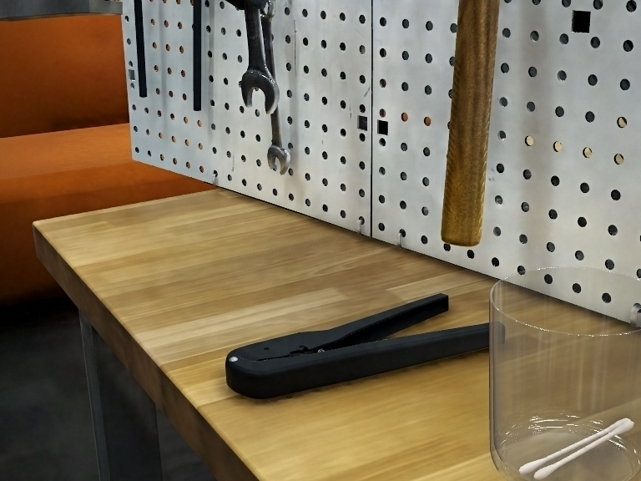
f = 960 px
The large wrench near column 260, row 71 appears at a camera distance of 0.775 m.
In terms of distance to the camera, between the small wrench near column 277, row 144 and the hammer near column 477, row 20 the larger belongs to the small wrench.
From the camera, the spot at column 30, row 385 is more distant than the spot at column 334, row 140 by 1.337 m.
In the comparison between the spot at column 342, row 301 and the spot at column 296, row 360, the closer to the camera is the spot at column 296, row 360.
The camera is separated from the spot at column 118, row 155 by 2.531 m.
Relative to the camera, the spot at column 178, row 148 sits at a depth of 1.076 m.
